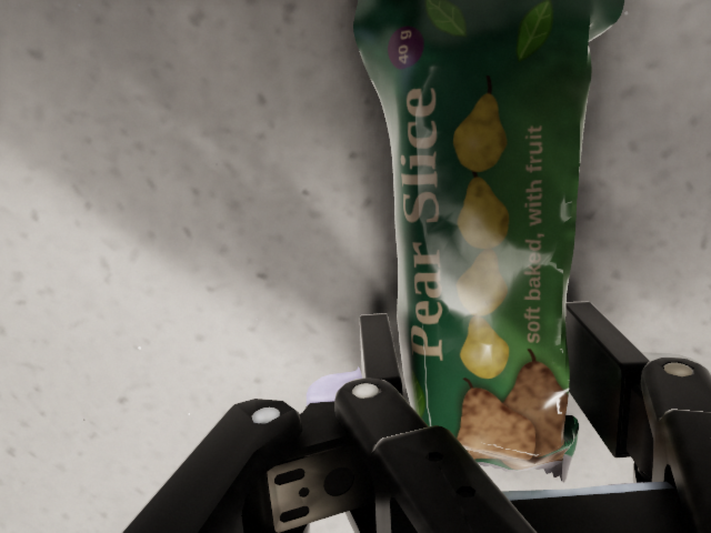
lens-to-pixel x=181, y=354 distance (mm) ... 171
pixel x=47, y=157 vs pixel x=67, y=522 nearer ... pixel x=47, y=157
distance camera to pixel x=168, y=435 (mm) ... 178
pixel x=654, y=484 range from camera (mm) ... 97
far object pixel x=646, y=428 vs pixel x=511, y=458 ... pixel x=511, y=458
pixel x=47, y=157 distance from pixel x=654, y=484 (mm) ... 141
